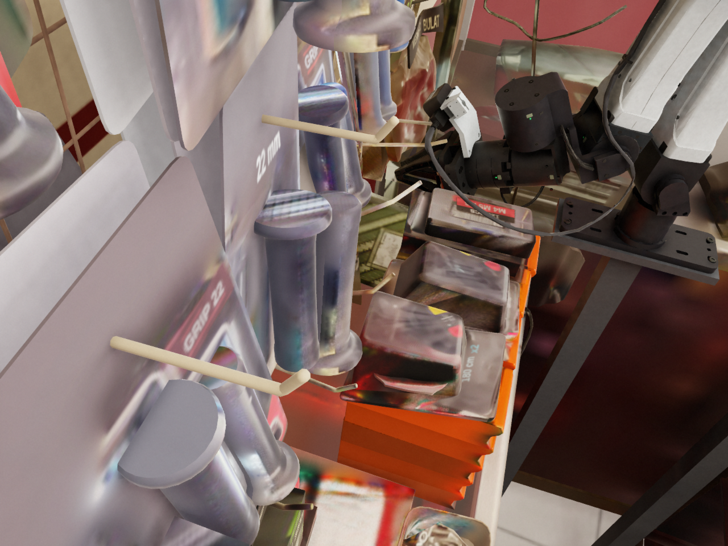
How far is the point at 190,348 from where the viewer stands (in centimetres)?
27.2

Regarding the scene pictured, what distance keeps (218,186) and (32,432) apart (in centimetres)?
15.6

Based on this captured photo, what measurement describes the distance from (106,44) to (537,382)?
1015 millimetres

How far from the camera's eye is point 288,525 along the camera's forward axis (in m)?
0.443

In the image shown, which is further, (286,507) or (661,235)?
(661,235)

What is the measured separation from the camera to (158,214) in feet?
0.765

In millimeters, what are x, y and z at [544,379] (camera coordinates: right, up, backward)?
(308, -182, -1047)

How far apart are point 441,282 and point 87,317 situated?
439mm

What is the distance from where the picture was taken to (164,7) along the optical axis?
177mm

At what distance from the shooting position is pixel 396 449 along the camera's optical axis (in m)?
0.662

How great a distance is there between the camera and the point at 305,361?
387 millimetres

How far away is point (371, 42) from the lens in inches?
9.88

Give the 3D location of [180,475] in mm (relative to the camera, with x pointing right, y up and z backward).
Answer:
(-70, -77, -233)

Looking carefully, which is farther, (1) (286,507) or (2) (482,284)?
(2) (482,284)

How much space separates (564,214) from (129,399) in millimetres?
695

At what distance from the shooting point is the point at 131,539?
254 mm
